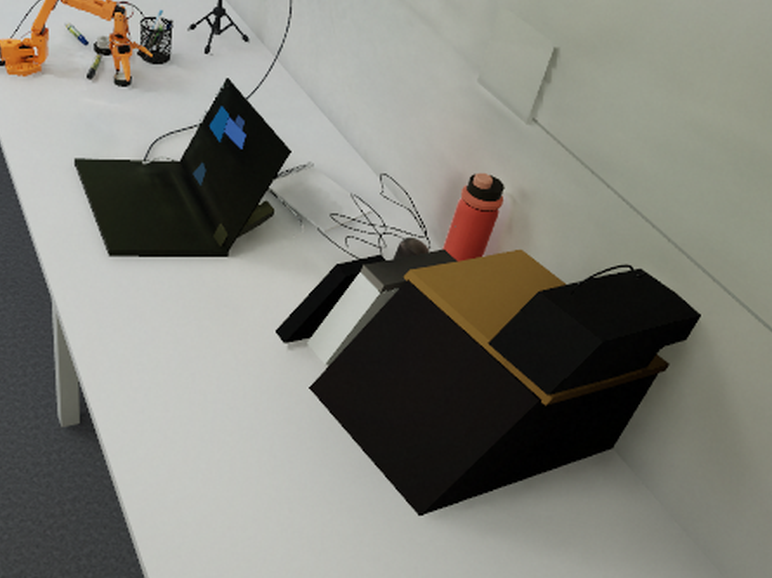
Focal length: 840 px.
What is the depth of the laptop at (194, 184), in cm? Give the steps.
Real span ~ 41.4 cm
Endpoints: (100, 234), (280, 139)
Span in the image = sqrt((280 - 100)**2 + (234 - 139)**2) = 204 px
Distance = focal length * real span / span in the image = 840 * 41.4 / 204 = 170.5 cm
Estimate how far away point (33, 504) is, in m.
2.051
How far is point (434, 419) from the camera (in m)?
1.320
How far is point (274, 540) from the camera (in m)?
1.233
